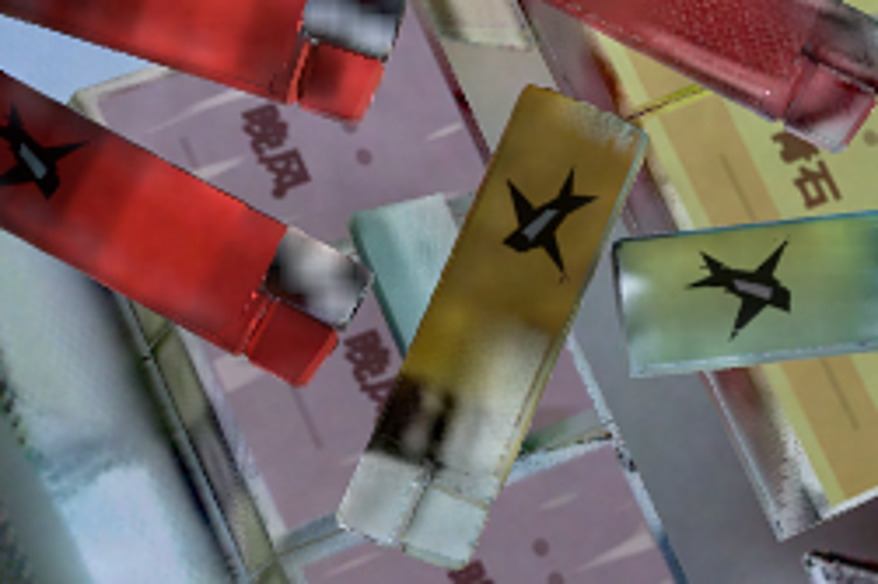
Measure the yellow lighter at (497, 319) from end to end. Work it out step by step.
True size ≈ 7.9 cm
Opposite edges: (400, 544), (591, 105)
Size in pixels = √((591 - 400)² + (544 - 105)²) = 479 px
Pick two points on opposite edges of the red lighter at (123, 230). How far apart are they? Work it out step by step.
True size ≈ 2.3 cm
Opposite edges: (97, 279), (163, 157)
Size in pixels = √((163 - 97)² + (279 - 157)²) = 139 px
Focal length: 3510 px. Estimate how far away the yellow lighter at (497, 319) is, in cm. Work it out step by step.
Distance = focal length · true size / size in pixels = 3510 · 7.9 / 479 = 57.9 cm
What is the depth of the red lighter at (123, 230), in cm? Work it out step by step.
Distance = focal length · true size / size in pixels = 3510 · 2.3 / 139 = 58.1 cm
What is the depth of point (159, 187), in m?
0.580
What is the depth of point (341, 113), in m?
0.583
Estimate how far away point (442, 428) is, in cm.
57.3
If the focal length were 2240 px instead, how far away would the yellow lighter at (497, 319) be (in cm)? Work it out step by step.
Distance = focal length · true size / size in pixels = 2240 · 7.9 / 479 = 36.9 cm
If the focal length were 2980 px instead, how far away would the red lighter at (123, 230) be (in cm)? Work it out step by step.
Distance = focal length · true size / size in pixels = 2980 · 2.3 / 139 = 49.3 cm
